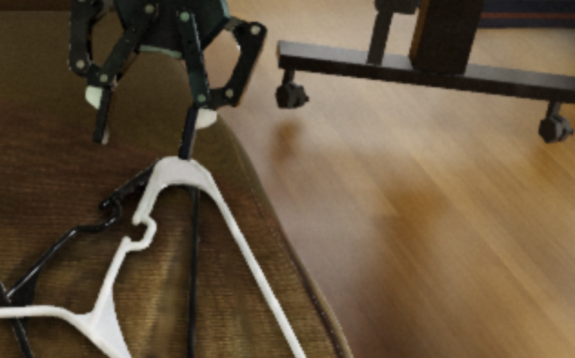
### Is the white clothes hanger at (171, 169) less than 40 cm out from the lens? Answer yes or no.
no

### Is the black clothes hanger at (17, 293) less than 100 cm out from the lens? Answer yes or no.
yes

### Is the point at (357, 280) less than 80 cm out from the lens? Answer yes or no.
no

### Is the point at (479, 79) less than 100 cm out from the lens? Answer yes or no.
no

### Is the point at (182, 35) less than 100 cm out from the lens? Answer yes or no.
yes

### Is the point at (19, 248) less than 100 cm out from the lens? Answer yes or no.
yes

